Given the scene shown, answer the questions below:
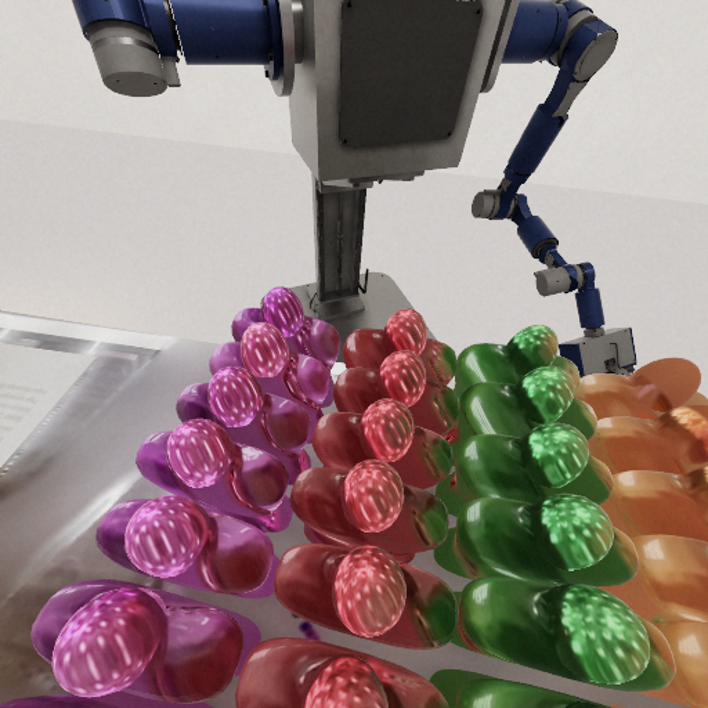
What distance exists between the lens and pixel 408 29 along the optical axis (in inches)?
17.26

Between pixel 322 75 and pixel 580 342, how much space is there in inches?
25.98

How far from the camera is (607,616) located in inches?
4.03

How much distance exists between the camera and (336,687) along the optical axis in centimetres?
9.1

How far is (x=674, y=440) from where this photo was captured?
163 mm

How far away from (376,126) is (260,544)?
22.98 inches

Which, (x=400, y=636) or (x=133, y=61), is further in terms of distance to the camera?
(x=133, y=61)

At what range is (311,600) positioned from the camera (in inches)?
4.70

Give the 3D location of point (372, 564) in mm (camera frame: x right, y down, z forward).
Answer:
(6, 70, 107)

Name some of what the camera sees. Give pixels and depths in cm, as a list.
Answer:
- purple bottle (187, 636): 11.0 cm
- red waisted bottle (310, 587): 12.0 cm
- green waisted bottle (510, 617): 11.8 cm

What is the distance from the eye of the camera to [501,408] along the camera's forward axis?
0.180 meters

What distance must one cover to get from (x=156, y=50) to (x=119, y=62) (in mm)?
57

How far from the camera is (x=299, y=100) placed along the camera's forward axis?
53.6 cm

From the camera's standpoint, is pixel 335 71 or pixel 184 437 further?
pixel 335 71

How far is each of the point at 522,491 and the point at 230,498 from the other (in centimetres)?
14.1

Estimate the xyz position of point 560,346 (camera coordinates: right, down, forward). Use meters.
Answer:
(0.443, -0.016, 0.697)

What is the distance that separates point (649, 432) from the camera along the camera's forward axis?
170 mm

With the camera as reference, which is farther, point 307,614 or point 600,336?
point 600,336
